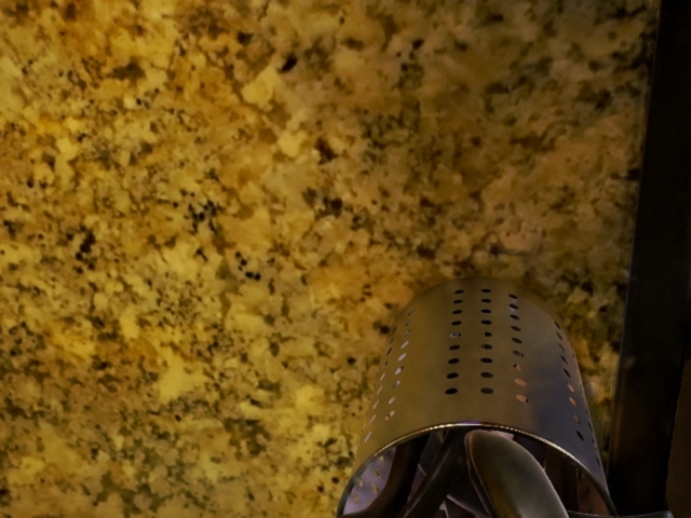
> i need the depth for the silver utensil holder at (418, 380)
Answer in cm.
38.3
> How far from the spot at (217, 370) is the spot at (401, 26)? Answer in cm.
25.0
> I'd like the distance from the camera to the spot at (217, 370). Answer in cm.
54.7
> does the spot at (401, 26) exceed 28 centimetres in distance from the camera
Return a boolean.
True
> Depth reading at the spot at (364, 335)? Answer in cm.
52.1
> Find the depth of the spot at (529, 243). Answer in cm.
48.5
> Checking: how far is the spot at (288, 290) from my camera right now? Answer in cm.
52.0
> The silver utensil holder at (418, 380) to the spot at (529, 243), how far? Answer in cm.
14.3
